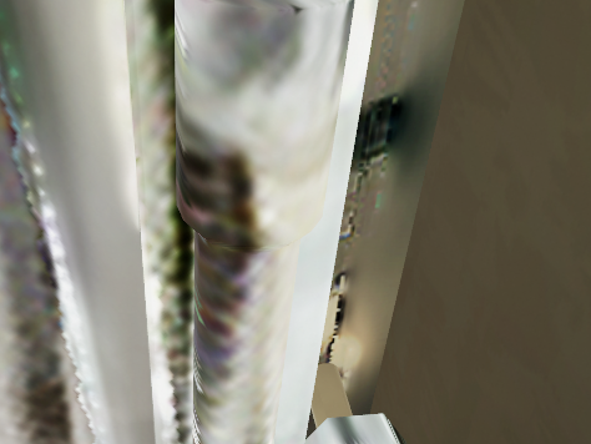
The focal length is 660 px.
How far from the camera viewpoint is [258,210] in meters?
0.064

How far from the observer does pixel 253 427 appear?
0.280ft

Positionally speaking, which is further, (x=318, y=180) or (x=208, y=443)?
(x=208, y=443)

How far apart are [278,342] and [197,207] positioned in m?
0.022

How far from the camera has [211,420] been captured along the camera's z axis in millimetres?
85

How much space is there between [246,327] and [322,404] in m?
0.117

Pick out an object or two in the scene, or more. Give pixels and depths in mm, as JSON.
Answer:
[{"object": "mottled metallic rod", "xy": [276, 53], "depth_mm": 55}]

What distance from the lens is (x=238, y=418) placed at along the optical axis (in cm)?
8.4

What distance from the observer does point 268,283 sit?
72 millimetres

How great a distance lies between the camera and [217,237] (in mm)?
66

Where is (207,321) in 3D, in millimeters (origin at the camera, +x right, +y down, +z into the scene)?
(-10, 12, 76)

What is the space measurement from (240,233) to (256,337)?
16 millimetres

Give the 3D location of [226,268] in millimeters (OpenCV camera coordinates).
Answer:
(-7, 5, 70)

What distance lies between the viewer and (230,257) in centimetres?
6.9

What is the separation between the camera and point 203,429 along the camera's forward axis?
0.286ft

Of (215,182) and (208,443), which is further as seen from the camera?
(208,443)

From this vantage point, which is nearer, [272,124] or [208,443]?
[272,124]
